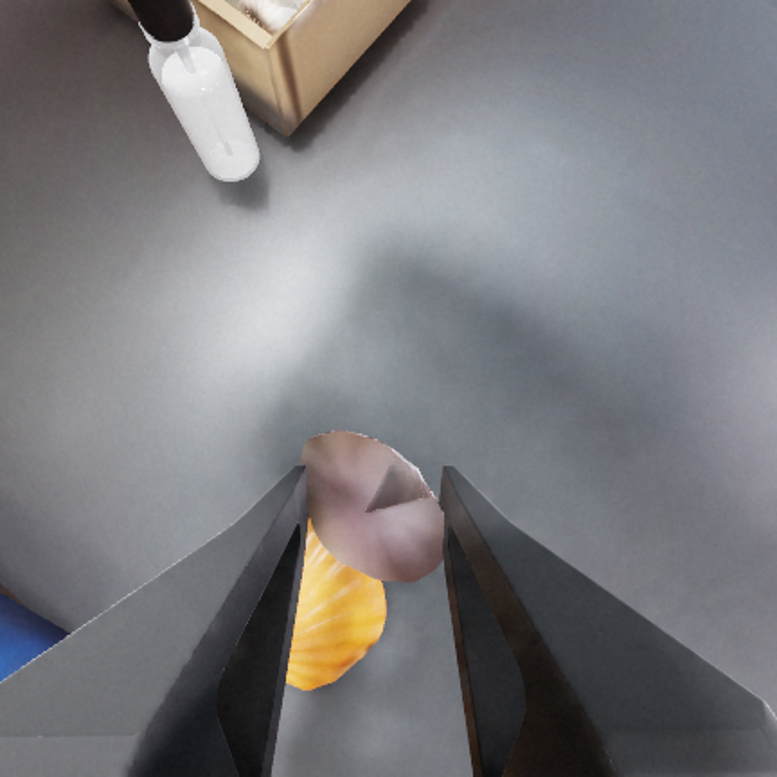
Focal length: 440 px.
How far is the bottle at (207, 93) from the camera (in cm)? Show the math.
Actual size ≈ 2.3 cm
Opposite edges: (171, 107), (234, 84)
Size in pixels = sqrt((234 - 171)^2 + (107 - 84)^2) = 67 px
Depth = focal length * actual size / size in pixels = 440 * 2.3 / 67 = 15.1 cm
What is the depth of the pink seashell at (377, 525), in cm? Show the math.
Actual size ≈ 3.9 cm
Opposite edges: (364, 435), (386, 580)
Size in pixels = sqrt((386 - 364)^2 + (580 - 435)^2) = 147 px
Depth = focal length * actual size / size in pixels = 440 * 3.9 / 147 = 11.7 cm
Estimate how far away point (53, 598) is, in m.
0.166
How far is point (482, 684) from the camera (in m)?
0.087
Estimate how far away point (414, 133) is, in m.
0.201
